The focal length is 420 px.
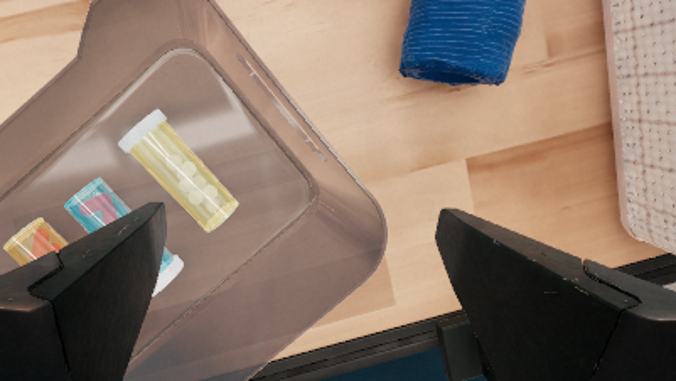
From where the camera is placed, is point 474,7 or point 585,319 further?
point 474,7

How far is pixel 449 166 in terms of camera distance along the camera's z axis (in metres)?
0.254

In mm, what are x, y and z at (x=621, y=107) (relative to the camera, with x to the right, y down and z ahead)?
(150, -47, 263)

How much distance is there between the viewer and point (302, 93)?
0.736 ft

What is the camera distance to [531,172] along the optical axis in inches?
10.56

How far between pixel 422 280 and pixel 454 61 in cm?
12.9

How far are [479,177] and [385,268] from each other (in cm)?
7.5

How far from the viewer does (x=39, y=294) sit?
5.4 centimetres

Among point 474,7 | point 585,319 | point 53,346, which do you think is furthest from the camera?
point 474,7

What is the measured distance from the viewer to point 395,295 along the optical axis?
26.0 centimetres

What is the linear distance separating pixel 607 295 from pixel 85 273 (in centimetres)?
8.1

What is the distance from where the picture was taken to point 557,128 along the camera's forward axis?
0.267 metres

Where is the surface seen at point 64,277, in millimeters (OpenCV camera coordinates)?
(-43, 14, 59)

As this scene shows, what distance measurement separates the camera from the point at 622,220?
0.929 ft

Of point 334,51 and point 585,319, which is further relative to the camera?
point 334,51

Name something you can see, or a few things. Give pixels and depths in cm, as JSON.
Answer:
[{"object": "yellow pill bottle", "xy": [208, 201], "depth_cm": 19.6}]

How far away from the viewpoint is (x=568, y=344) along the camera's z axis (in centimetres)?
7.8

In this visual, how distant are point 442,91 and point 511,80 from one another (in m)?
0.040
